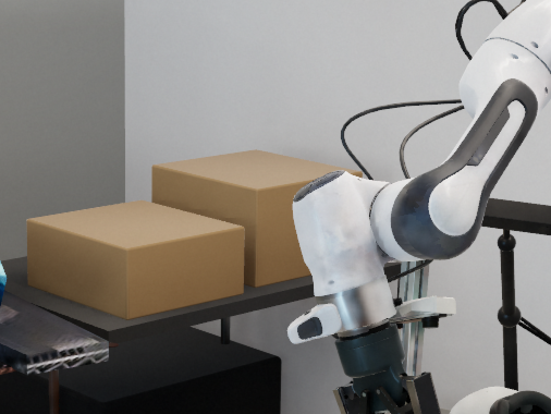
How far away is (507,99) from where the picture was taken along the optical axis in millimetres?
1888

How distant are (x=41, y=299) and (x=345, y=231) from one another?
161.8 centimetres

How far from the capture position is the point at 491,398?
2402 millimetres

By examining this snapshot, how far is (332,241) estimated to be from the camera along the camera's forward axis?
1837 mm

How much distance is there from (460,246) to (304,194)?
190mm

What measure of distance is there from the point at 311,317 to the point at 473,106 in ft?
1.076

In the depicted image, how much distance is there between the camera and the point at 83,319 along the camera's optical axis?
125.95 inches

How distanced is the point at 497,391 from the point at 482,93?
67.2 centimetres

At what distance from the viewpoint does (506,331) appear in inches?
98.59

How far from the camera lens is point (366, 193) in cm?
188.5

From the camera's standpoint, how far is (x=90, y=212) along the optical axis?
11.406ft

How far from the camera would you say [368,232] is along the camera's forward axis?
1859 mm

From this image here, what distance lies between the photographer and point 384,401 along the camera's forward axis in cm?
186.1

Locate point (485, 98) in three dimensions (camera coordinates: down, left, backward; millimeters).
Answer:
(-128, -249, -1903)

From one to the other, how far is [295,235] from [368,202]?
1.634m

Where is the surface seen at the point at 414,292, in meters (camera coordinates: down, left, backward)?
(0.125, -0.203, -2.335)

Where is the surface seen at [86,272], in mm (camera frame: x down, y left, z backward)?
(136, 389, -3273)
